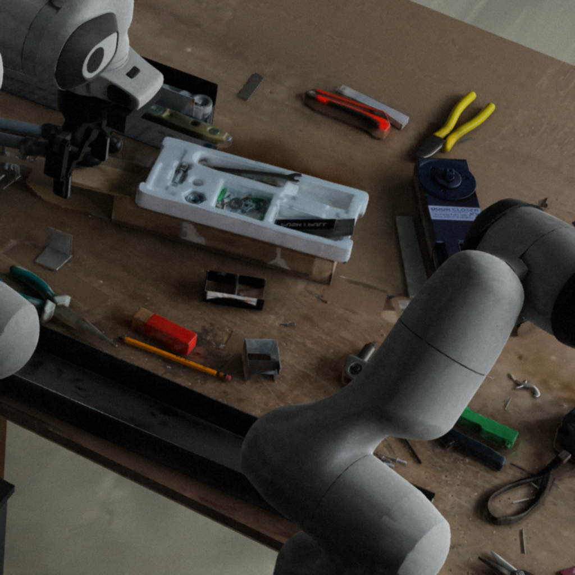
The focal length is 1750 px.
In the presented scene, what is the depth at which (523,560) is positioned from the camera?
2.279 meters

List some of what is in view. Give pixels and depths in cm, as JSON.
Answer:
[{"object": "rivet gun", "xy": [500, 437], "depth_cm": 240.1}, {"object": "teal handled pliers", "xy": [51, 306], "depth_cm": 245.6}, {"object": "yellow handled pliers", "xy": [438, 142], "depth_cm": 287.4}, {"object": "white tray", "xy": [163, 194], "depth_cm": 256.5}]

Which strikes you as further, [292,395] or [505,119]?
[505,119]

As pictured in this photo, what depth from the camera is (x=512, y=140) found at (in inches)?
115.36

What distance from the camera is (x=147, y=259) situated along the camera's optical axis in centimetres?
258.9

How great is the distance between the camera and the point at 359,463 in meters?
1.834

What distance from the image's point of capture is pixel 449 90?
3005 millimetres

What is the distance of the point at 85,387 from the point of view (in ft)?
7.817

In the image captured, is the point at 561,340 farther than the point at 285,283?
No

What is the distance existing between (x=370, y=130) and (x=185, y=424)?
2.406 feet

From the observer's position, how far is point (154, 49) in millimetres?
2967

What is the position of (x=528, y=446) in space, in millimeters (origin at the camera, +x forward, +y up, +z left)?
(2428, -220, -335)

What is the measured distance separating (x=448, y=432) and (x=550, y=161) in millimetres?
681

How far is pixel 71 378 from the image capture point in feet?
7.843

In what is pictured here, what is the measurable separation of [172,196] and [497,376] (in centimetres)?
54.0

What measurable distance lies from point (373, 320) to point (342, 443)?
29.48 inches

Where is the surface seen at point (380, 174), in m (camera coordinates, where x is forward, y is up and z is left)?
(2.813, 0.182, -0.149)

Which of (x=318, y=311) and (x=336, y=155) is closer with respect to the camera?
(x=318, y=311)
